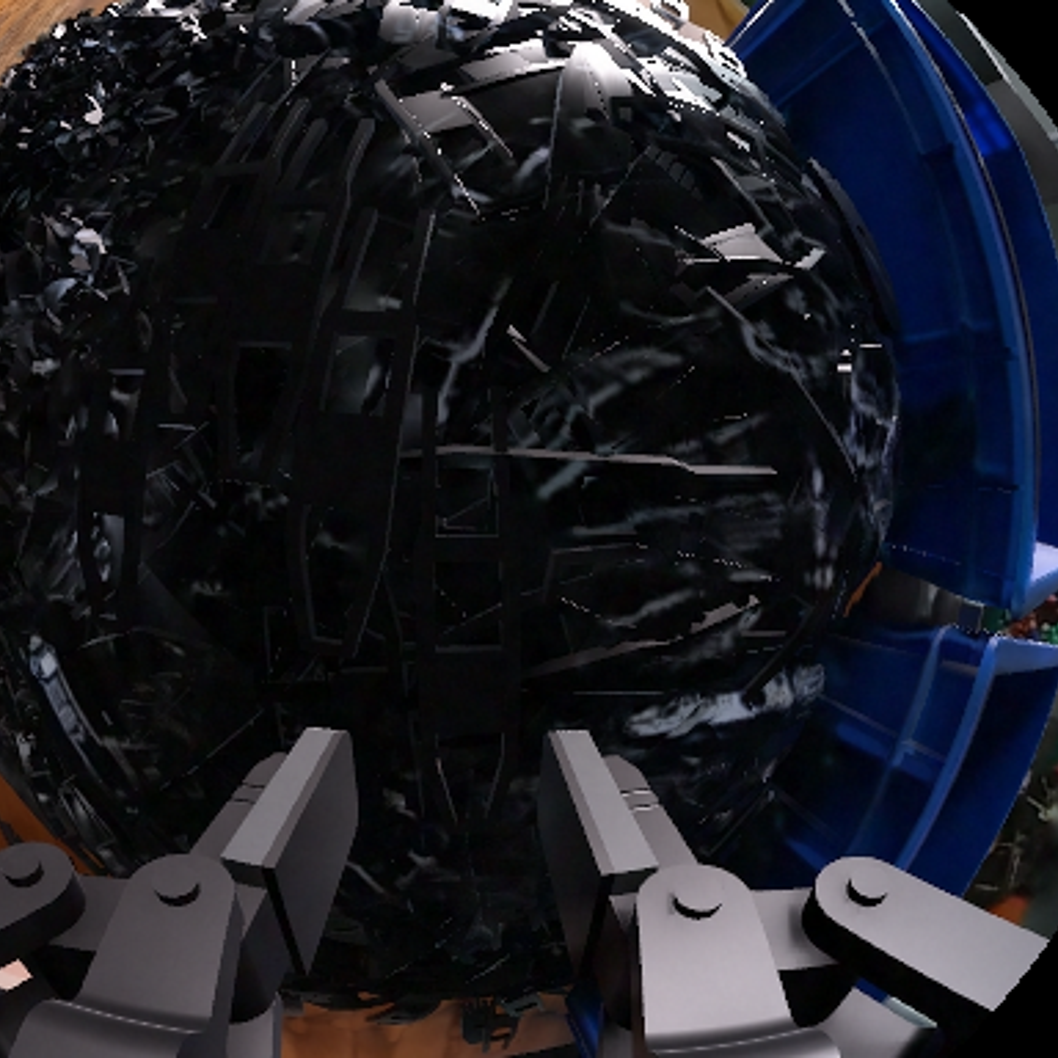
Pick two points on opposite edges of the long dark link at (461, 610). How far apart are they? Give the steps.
Real size ≈ 2.2 cm
Endpoints: (416, 610), (520, 610)
Size in the image = 520 - 416 = 104 px
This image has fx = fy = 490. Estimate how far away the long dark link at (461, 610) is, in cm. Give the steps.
Depth = focal length × real size / size in the image = 490 × 2.2 / 104 = 10.4 cm
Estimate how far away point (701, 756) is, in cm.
12.2
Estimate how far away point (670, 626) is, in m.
0.107
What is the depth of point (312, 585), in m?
0.108
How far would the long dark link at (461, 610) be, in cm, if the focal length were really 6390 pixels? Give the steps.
Depth = focal length × real size / size in the image = 6390 × 2.2 / 104 = 135.2 cm
